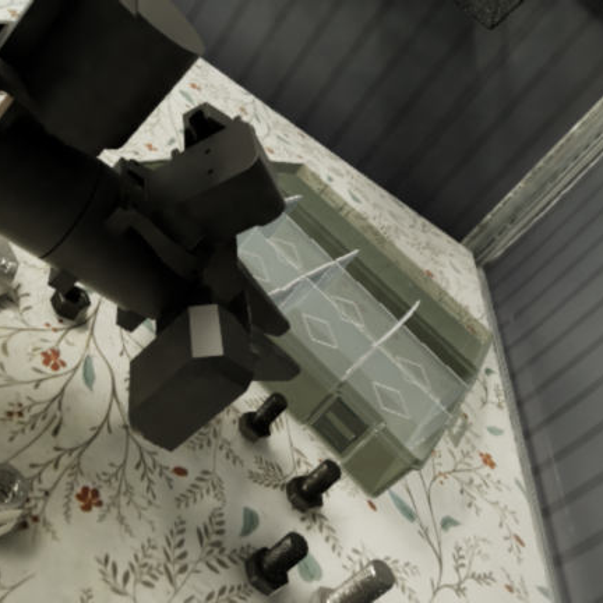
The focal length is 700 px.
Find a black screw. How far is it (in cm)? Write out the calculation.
Pixel: (263, 578)
Edge pixels: (248, 583), (306, 544)
Size in the image = √((306 − 248)² + (583 − 544)²) = 70 px
Real size ≈ 3.7 cm
Distance = focal length × real size ÷ size in the image = 700 × 3.7 ÷ 70 = 37.0 cm
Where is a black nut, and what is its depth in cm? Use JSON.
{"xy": [64, 309], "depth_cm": 42.9}
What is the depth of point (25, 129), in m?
0.304
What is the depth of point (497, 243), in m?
1.070
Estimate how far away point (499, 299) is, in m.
0.978
